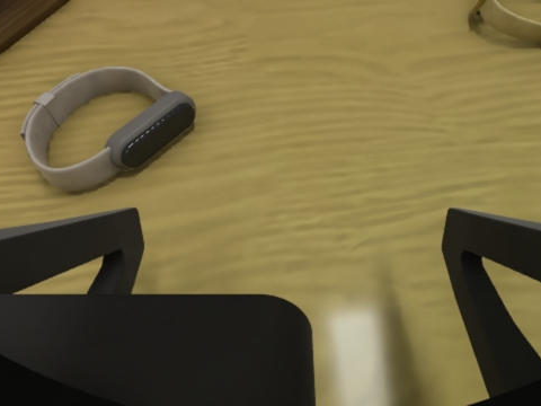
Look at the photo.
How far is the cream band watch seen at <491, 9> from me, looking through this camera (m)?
0.242 meters
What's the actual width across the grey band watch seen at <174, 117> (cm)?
6.9 centimeters
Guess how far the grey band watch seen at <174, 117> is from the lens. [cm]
20.2 centimeters
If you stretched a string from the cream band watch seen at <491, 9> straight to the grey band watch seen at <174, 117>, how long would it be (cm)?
18.6 centimeters
